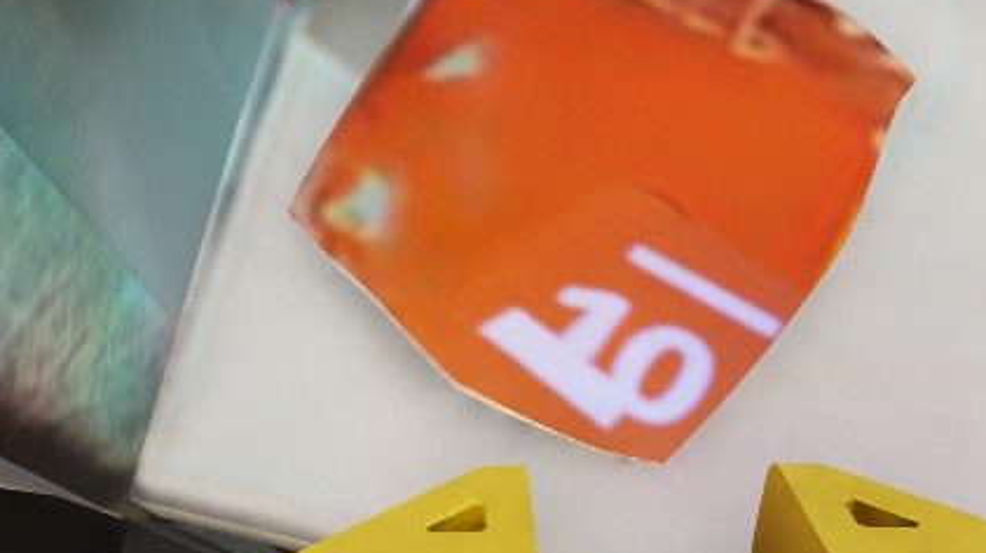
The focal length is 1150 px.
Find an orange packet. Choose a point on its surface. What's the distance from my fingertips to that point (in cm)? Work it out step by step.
Where the fingertips would meet: at (644, 495), depth ~ 10.6 cm
Orange packet: at (619, 287), depth ~ 16.0 cm
Forward = object depth - fingertip depth = 16.0 - 10.6 = 5.4 cm
Right of the fingertips ~ 0.4 cm
Down from the fingertips ~ -2.4 cm
Straight-line distance = sqrt(forward**2 + right**2 + down**2) = sqrt(5.4**2 + 0.4**2 + (-2.4)**2) = 5.9 cm
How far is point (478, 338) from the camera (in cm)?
15.3
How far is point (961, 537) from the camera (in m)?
0.09
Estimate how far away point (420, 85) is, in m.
0.17
